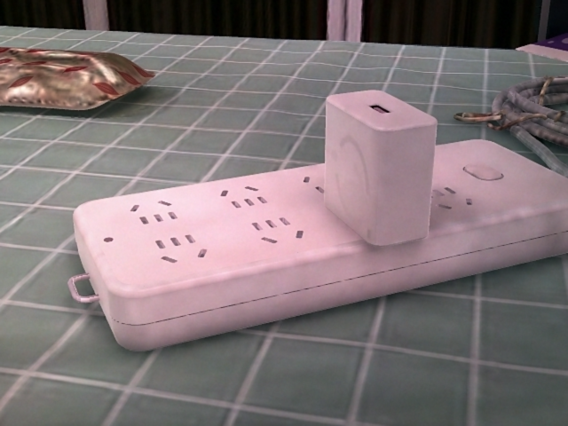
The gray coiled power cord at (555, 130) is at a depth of 20.4 inches.
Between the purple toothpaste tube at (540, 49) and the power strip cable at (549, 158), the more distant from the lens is the power strip cable.
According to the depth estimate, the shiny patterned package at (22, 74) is 23.3 inches from the camera.
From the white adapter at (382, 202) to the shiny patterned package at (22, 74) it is 14.6 inches.
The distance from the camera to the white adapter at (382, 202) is 12.5 inches.
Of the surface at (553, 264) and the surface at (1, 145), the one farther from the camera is the surface at (1, 145).
